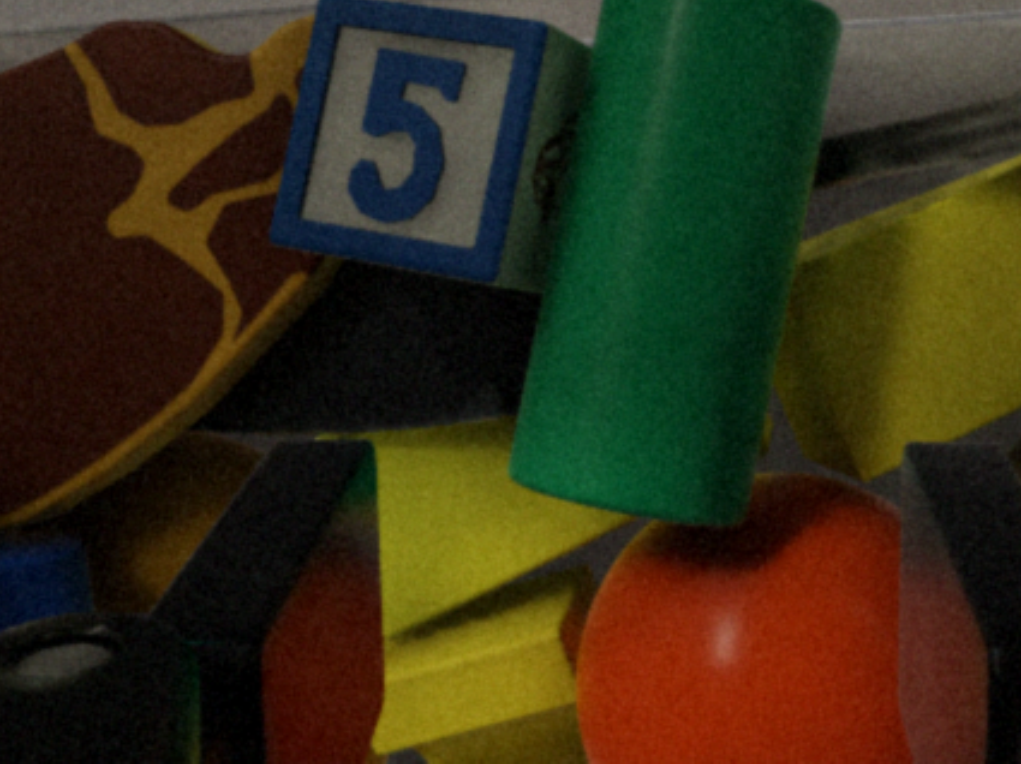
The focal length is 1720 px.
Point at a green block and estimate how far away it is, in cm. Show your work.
Position in the image: (647, 267)
Edge pixels: (557, 220), (794, 267)
Apparent size = √((794 − 557)² + (267 − 220)²) = 242 px
Actual size ≈ 2.8 cm
Distance from the camera = focal length × actual size / apparent size = 1720 × 2.8 / 242 = 19.9 cm
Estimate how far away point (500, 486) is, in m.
0.227
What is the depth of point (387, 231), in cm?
19.5
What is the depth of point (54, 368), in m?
0.225
